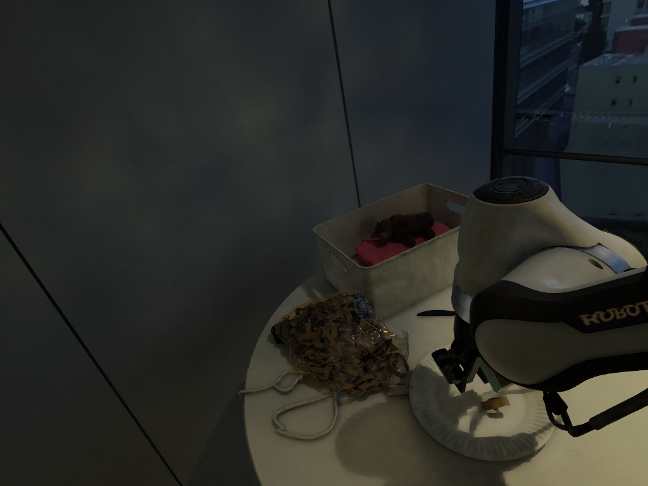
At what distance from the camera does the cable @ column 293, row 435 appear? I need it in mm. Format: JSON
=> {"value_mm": 618}
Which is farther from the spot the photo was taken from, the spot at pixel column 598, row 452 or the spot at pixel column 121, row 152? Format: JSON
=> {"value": "spot at pixel column 121, row 152"}
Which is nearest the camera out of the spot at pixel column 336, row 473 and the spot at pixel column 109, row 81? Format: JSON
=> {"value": "spot at pixel column 336, row 473"}
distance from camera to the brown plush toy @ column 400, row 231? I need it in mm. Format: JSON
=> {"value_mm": 923}
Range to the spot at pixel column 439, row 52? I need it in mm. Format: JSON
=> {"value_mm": 1485}
